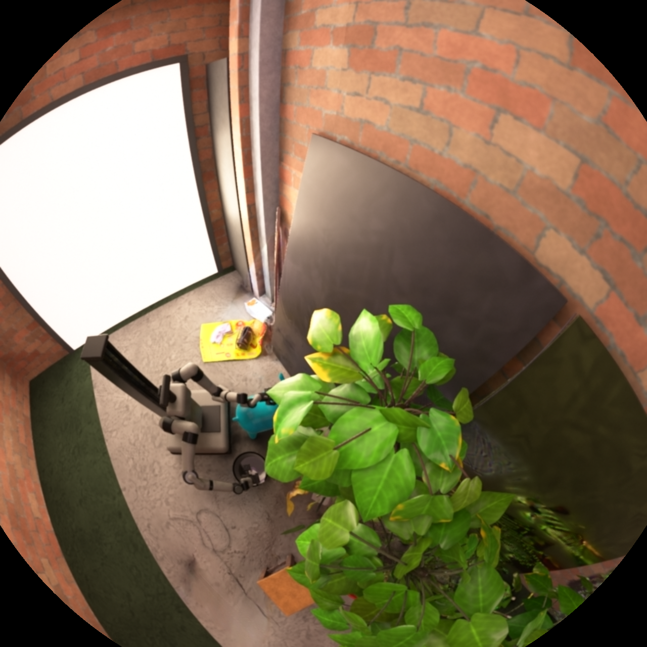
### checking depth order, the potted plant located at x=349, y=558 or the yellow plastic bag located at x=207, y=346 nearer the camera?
The potted plant

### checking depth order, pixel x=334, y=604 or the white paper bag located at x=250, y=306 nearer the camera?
Pixel x=334, y=604

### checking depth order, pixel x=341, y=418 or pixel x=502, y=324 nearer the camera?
Pixel x=341, y=418

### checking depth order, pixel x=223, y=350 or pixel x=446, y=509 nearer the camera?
Pixel x=446, y=509

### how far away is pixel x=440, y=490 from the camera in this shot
50.1 centimeters

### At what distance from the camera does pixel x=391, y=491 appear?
49.7 centimeters

